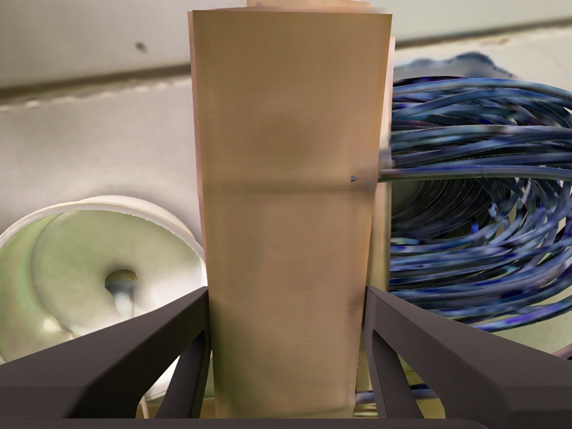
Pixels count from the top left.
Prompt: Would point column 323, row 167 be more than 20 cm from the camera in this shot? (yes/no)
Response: No.

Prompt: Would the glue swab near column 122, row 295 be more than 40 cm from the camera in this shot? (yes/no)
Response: No.

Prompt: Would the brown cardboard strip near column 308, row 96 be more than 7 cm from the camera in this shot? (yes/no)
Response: Yes.

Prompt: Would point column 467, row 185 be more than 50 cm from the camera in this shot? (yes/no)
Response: No.

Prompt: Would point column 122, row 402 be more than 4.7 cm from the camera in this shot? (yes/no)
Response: Yes.

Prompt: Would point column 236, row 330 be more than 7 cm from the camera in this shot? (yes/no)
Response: Yes.

